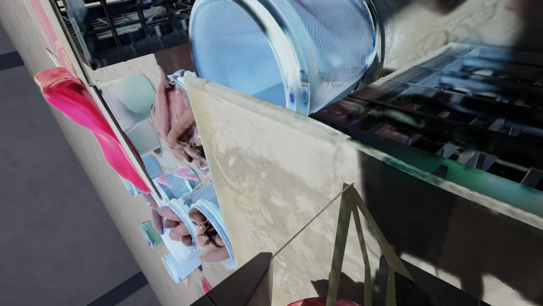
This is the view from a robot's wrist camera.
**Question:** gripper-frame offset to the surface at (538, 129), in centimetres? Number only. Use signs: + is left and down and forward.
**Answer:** (-16.4, -3.1, 13.8)

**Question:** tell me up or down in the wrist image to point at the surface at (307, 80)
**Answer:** up

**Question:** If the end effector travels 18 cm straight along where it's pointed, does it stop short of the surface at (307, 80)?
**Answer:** Yes.

